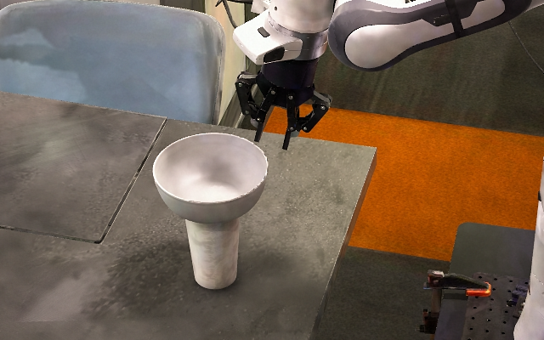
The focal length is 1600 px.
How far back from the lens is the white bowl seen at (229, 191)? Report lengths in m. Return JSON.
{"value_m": 2.42}
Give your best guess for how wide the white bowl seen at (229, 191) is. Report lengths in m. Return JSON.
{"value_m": 0.17}
